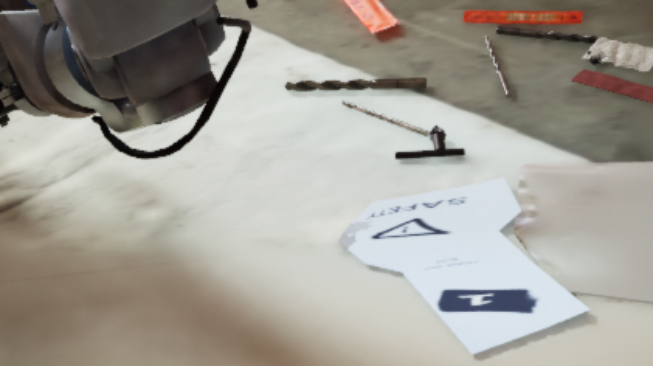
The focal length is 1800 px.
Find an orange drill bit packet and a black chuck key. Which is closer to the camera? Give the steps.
Orange drill bit packet: pixel (570, 14), depth ≈ 161.2 cm
Black chuck key: pixel (438, 140), depth ≈ 142.5 cm
Comparison: 142.5 < 161.2
Closer to the camera: black chuck key
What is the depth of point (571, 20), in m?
1.603
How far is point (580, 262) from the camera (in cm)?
128.9
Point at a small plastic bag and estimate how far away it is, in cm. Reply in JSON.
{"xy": [628, 53], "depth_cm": 153.2}
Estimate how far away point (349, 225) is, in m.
1.344
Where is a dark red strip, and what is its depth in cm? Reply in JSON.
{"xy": [622, 86], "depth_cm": 149.8}
